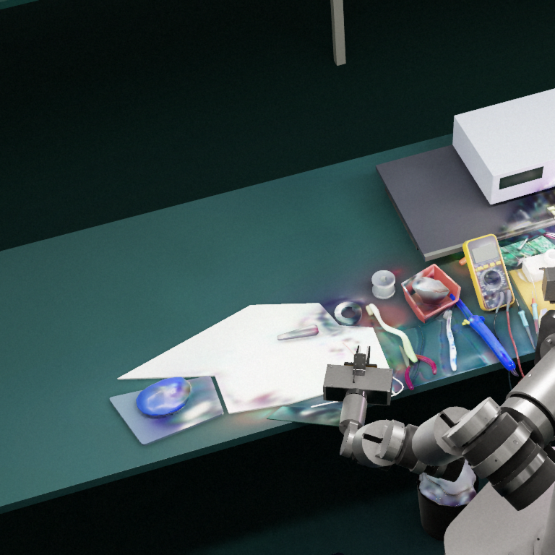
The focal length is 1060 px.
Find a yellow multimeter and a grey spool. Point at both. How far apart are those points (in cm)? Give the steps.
Yellow multimeter: at (491, 293), depth ≈ 265.2 cm
Grey spool: at (384, 277), depth ≈ 272.2 cm
Gap across the image ≈ 26.3 cm
Depth gap = 272.2 - 265.2 = 7.0 cm
Total distance = √(gap across the image² + depth gap²) = √(26.3² + 7.0²) = 27.2 cm
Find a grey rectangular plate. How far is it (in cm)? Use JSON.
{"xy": [203, 406], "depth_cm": 254.6}
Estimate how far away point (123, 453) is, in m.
2.489
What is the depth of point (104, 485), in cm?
324.4
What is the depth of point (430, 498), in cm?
287.4
